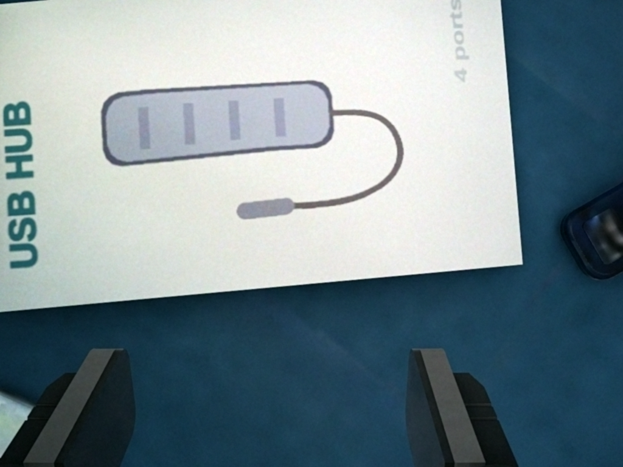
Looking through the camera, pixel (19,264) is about 232 millimetres away.
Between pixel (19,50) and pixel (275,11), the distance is 95 millimetres.
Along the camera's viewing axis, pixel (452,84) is 235 millimetres out.
